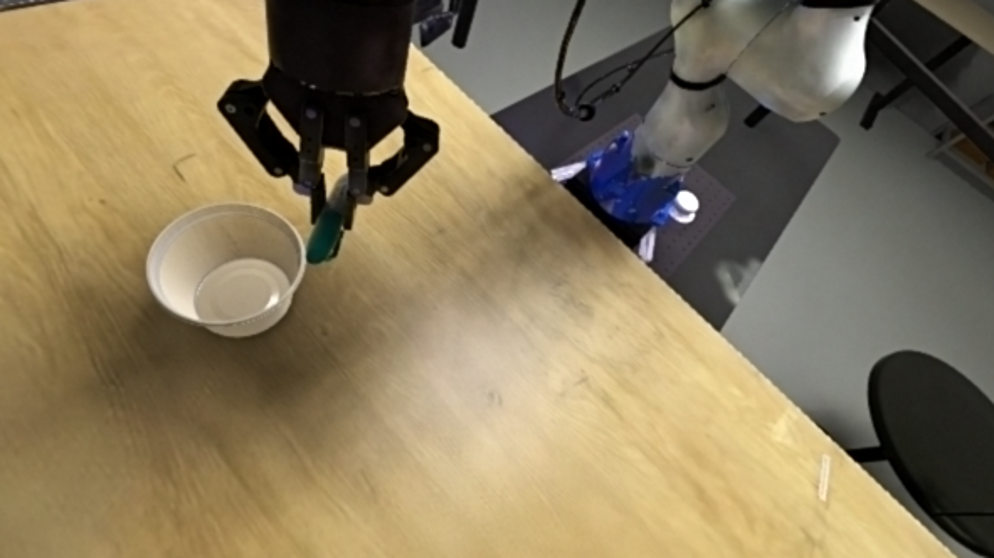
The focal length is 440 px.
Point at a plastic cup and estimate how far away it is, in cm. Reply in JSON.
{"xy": [248, 244], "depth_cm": 43.4}
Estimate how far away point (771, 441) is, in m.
0.526
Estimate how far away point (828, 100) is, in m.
0.515
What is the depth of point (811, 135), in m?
1.279
